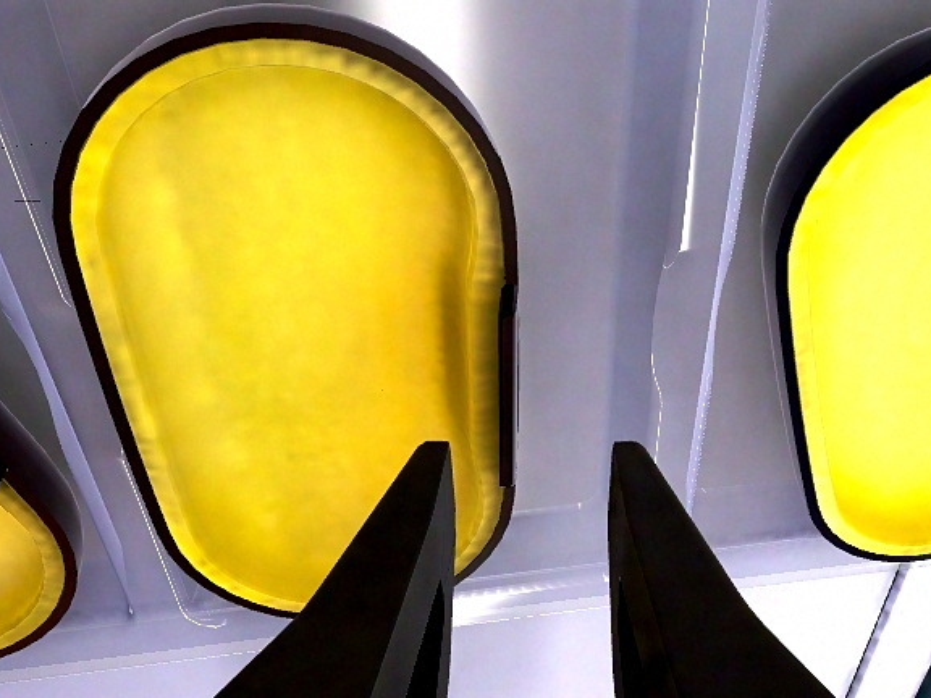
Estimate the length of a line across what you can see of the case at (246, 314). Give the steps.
True size ≈ 4.6 cm
Edge pixels: (87, 347), (516, 261)
Apparent size = √((516 - 87)² + (347 - 261)²) = 438 px
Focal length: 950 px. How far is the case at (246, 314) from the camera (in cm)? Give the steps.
Depth = focal length · true size / apparent size = 950 · 4.6 / 438 = 10.0 cm
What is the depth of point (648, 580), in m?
0.077
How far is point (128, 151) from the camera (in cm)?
9.4
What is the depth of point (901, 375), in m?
0.136
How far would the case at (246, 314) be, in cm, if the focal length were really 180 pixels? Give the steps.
Depth = focal length · true size / apparent size = 180 · 4.6 / 438 = 1.9 cm
